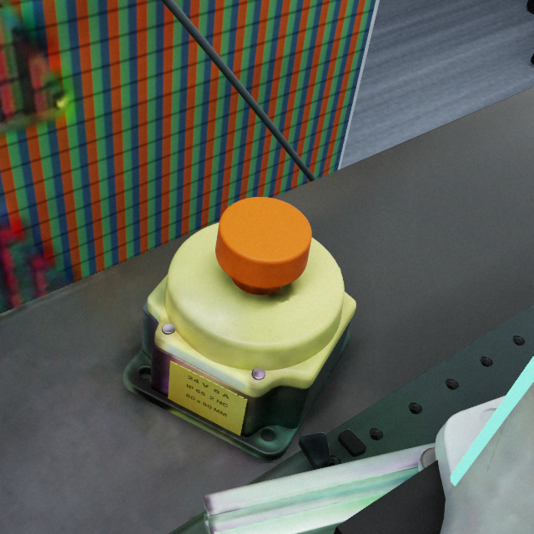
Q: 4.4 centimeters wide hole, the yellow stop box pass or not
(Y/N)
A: N.
